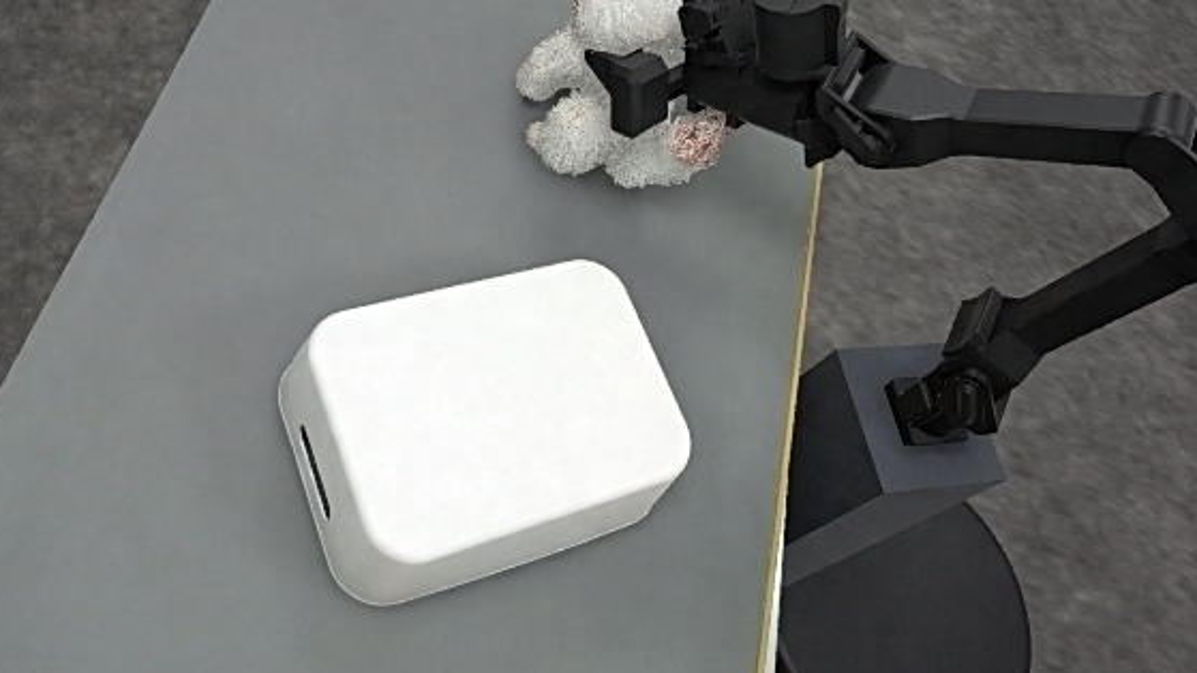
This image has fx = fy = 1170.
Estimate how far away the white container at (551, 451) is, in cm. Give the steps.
Real size ≈ 21.1 cm
Edge pixels: (443, 289), (527, 561)
Size in pixels = √((527 − 443)² + (561 − 289)²) = 285 px
Distance = focal length × real size / size in pixels = 1170 × 21.1 / 285 = 86.6 cm
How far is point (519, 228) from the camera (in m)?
1.05
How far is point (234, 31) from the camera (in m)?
1.06
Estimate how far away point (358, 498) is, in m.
0.79
